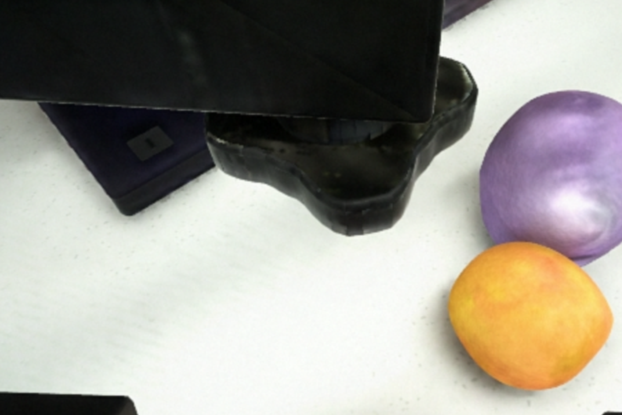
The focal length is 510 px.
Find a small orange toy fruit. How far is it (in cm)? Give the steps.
Pixel: (507, 302)
Opposite edges: (472, 259), (582, 369)
Span in pixels = sqrt((582 - 472)^2 + (369 - 259)^2) = 156 px
Physical span ≈ 5.2 cm
Depth = focal length * physical span / span in pixels = 510 * 5.2 / 156 = 17.0 cm
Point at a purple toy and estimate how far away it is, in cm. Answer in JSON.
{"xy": [566, 165], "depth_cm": 17.9}
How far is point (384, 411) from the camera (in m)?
0.19
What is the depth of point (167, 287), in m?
0.23
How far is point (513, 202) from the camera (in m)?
0.19
